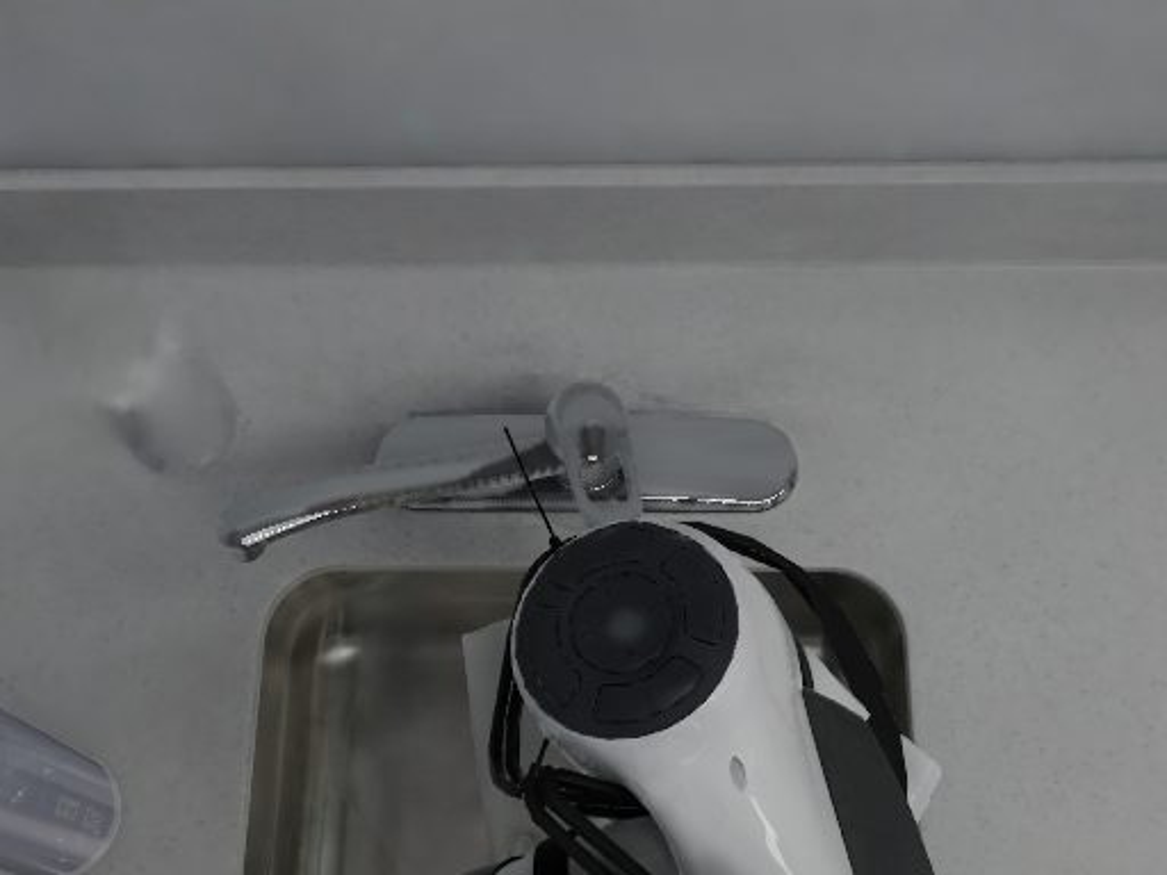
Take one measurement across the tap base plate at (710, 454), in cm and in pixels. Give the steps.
Actual size ≈ 5.9 cm
Edges: (713, 417), (713, 512)
Apparent size = 512 - 417 = 95 px
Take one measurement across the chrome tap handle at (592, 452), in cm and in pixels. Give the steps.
Actual size ≈ 4.0 cm
Edges: (561, 458), (633, 446)
Apparent size = sqrt((633 - 561)^2 + (458 - 446)^2) = 73 px
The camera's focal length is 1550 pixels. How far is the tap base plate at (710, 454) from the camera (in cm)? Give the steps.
Distance from the camera = focal length * actual size / apparent size = 1550 * 5.9 / 95 = 96.3 cm
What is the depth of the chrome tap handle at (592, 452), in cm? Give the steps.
Distance from the camera = focal length * actual size / apparent size = 1550 * 4.0 / 73 = 84.9 cm
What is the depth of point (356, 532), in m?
0.94
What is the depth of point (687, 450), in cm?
93.0
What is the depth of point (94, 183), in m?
0.92
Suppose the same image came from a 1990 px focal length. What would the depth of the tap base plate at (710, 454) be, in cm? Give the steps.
Distance from the camera = focal length * actual size / apparent size = 1990 * 5.9 / 95 = 123.6 cm
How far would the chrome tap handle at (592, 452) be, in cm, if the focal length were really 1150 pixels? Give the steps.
Distance from the camera = focal length * actual size / apparent size = 1150 * 4.0 / 73 = 63.0 cm
